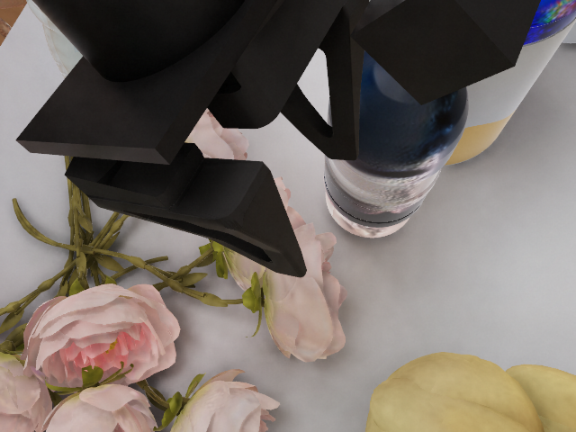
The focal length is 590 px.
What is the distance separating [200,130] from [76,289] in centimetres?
13.4

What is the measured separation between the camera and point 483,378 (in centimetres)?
33.4

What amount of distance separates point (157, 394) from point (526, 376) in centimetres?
23.6

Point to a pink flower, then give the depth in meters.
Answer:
(301, 313), 0.354 meters

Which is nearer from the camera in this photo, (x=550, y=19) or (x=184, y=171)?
(x=184, y=171)

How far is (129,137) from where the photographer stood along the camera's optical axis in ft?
0.475

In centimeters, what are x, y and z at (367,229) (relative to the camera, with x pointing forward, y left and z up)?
(42.8, -5.7, -0.9)

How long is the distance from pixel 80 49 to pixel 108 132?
2.9 cm

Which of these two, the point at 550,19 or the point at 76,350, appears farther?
the point at 76,350

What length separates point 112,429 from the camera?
1.146 feet

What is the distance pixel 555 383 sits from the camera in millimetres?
337

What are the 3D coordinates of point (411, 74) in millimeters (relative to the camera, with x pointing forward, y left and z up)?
(121, -25, 29)

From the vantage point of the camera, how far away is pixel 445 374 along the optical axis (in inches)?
13.12

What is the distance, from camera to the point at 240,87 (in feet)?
0.522

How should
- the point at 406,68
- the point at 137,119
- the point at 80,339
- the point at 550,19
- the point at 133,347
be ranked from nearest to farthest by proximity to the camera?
the point at 406,68
the point at 137,119
the point at 550,19
the point at 80,339
the point at 133,347

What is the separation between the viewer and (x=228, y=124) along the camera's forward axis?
0.175m

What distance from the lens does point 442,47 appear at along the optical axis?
0.112 meters
